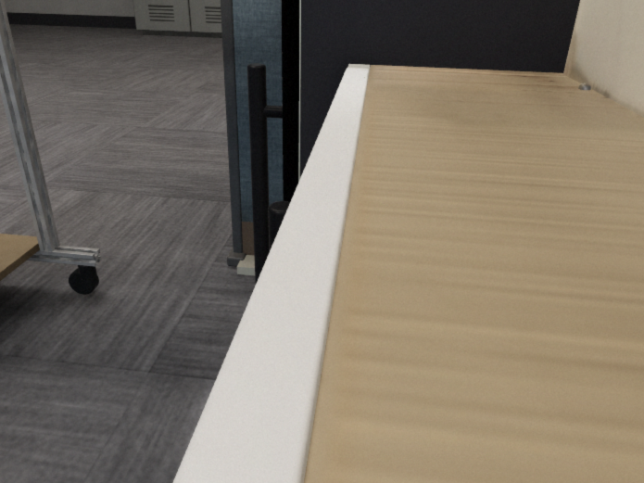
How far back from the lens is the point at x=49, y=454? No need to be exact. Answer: 21in, roughly.
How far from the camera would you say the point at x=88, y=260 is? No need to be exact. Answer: Around 29in.
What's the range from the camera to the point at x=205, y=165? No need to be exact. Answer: Its depth is about 49in.
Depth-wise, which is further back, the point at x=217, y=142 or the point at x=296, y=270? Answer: The farther one is the point at x=217, y=142.
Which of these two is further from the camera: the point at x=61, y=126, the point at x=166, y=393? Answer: The point at x=61, y=126 is further away.
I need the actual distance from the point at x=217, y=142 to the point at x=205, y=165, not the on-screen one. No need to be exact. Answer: ~8in
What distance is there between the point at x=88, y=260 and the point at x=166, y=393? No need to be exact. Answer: 10in or so.
